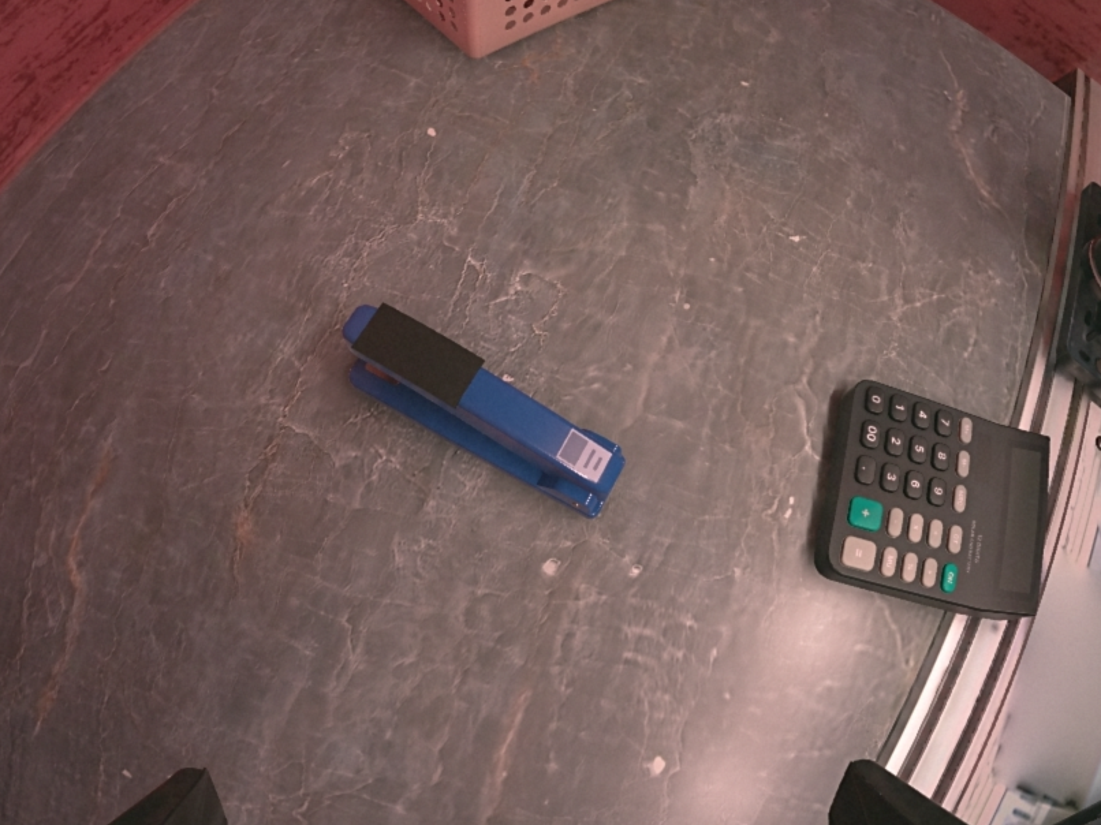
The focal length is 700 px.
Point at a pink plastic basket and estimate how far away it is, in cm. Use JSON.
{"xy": [467, 22], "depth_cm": 41.7}
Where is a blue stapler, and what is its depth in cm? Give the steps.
Location: (469, 414)
Edge pixels: (341, 329), (613, 484)
Size in the image = √((613 − 341)² + (484 − 329)²) = 313 px
Actual size ≈ 14.9 cm
Distance = focal length × actual size / size in the image = 700 × 14.9 / 313 = 33.3 cm
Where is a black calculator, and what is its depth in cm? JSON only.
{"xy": [933, 471], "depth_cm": 35.4}
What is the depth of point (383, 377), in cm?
36.3
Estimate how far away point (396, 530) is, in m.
0.35
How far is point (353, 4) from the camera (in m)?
0.47
